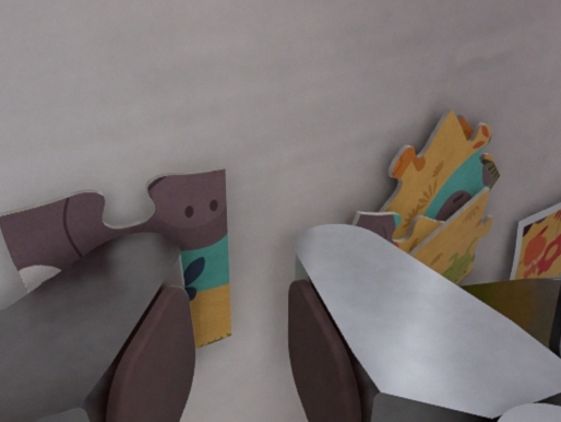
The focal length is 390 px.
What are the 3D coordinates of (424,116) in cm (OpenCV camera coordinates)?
(5.1, -3.4, 14.5)

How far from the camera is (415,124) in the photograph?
0.471 feet

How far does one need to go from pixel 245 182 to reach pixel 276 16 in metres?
0.04

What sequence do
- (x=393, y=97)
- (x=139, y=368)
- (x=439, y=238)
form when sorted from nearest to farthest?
(x=139, y=368), (x=393, y=97), (x=439, y=238)

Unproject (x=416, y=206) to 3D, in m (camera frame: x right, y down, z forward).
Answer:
(0.052, -0.002, 0.155)

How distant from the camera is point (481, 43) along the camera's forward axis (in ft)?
0.48

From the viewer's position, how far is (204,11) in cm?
8.6

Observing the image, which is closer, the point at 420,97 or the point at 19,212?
the point at 19,212

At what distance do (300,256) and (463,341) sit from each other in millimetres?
33

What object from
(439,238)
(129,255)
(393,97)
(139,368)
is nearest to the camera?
(139,368)

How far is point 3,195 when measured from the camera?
7.7 centimetres

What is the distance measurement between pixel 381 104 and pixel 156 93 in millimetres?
75

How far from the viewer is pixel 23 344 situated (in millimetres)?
62

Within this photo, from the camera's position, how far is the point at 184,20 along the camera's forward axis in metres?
0.08

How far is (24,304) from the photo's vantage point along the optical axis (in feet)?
0.23

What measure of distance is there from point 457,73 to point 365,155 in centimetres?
4.9

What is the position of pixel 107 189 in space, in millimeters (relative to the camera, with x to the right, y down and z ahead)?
(-40, -5, 89)

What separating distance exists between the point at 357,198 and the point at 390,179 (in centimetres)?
1.6

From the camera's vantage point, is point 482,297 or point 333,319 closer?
point 333,319

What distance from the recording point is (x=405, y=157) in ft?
0.45

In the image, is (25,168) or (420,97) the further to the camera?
(420,97)

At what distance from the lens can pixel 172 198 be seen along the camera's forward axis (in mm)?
97

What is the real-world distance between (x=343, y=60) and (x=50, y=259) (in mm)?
93
